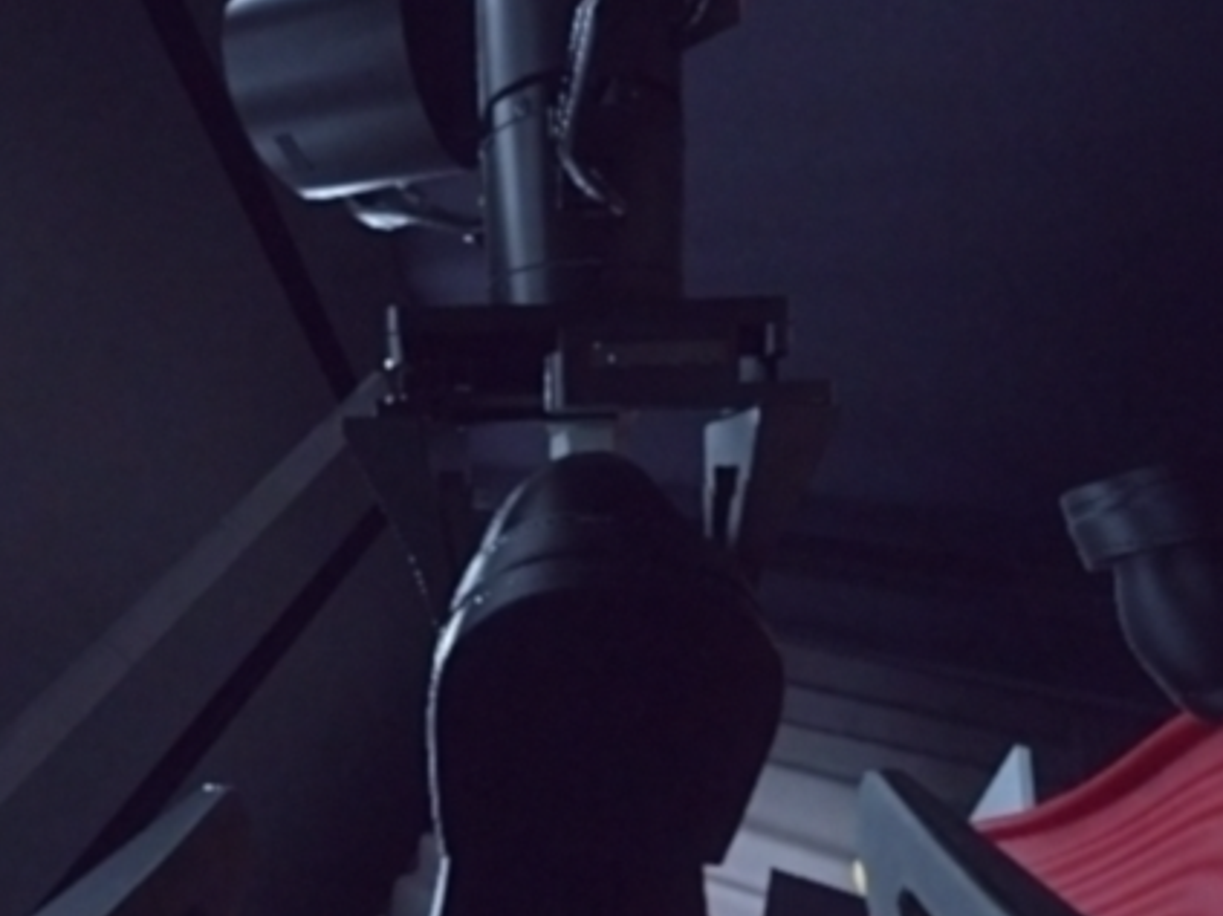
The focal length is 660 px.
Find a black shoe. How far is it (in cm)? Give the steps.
Position in the image: (539, 735)
Edge pixels: (430, 757), (763, 767)
Apparent size = sqrt((763 - 430)^2 + (767 - 757)^2) = 333 px
Real size: about 7.8 cm
Distance = focal length * real size / apparent size = 660 * 7.8 / 333 = 15.5 cm
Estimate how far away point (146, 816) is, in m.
1.326
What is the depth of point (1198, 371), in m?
1.222
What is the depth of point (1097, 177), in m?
1.082
